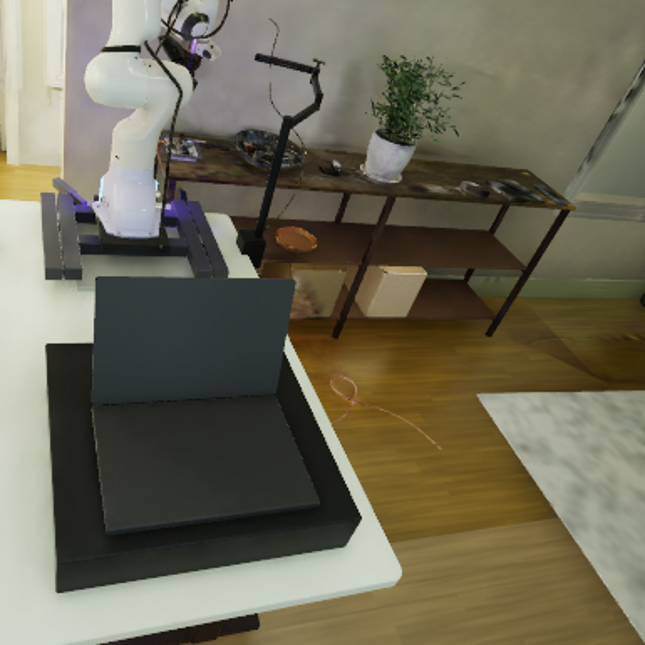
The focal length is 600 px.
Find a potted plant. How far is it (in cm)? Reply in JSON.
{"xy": [387, 151], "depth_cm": 223.5}
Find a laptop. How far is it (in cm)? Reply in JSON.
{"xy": [245, 476], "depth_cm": 96.8}
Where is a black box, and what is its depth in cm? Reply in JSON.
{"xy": [77, 563], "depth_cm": 82.5}
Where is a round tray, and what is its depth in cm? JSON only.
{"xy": [253, 134], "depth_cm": 232.1}
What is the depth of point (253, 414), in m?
1.077
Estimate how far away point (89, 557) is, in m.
0.827
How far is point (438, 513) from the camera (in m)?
2.108
